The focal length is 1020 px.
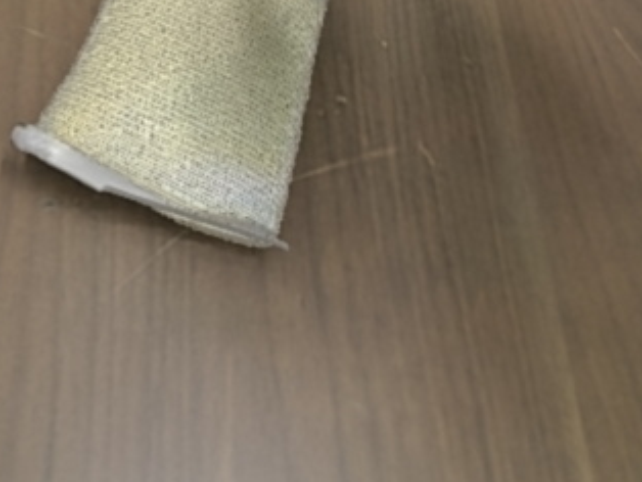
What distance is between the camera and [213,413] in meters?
0.289

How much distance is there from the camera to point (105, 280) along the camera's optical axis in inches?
11.84

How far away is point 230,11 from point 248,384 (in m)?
0.123

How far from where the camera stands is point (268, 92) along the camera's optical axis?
0.321m

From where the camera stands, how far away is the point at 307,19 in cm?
34.3

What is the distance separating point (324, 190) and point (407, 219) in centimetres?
2.9

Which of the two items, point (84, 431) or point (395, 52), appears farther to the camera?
point (395, 52)

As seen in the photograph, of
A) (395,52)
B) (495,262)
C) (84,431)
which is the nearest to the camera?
(84,431)

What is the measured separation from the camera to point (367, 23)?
0.381 m

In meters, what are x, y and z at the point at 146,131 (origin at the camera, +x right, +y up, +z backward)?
(-0.052, 0.033, -0.300)

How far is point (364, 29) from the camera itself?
37.9 cm

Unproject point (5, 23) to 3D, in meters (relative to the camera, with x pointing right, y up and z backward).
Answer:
(-0.109, 0.075, -0.340)

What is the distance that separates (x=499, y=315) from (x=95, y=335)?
12.7 centimetres

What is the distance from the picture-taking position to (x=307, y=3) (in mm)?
344

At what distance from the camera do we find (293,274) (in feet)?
1.045

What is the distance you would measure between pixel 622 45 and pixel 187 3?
0.586ft

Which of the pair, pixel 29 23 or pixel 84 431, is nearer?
pixel 84 431
